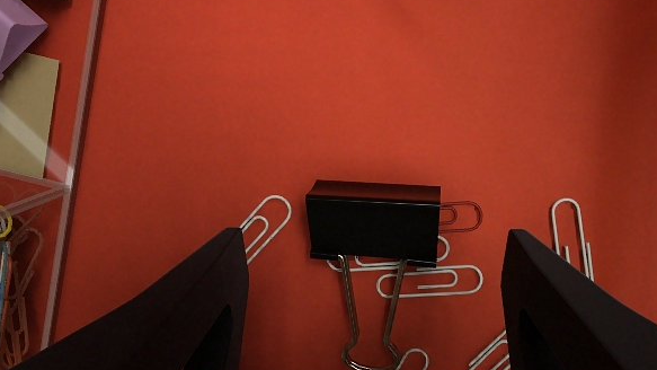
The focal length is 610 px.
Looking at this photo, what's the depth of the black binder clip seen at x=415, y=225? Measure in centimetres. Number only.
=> 14.3
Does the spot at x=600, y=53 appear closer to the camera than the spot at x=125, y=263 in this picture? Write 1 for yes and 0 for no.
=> 1
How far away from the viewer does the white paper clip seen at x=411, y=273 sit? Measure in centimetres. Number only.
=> 15.7
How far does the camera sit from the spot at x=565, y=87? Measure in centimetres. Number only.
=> 14.7
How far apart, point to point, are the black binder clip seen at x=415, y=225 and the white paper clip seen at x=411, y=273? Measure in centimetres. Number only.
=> 2.0
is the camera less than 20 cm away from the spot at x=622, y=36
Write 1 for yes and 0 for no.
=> 1
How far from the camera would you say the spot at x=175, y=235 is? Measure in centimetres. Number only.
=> 16.3
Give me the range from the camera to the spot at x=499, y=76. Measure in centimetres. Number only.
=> 14.9
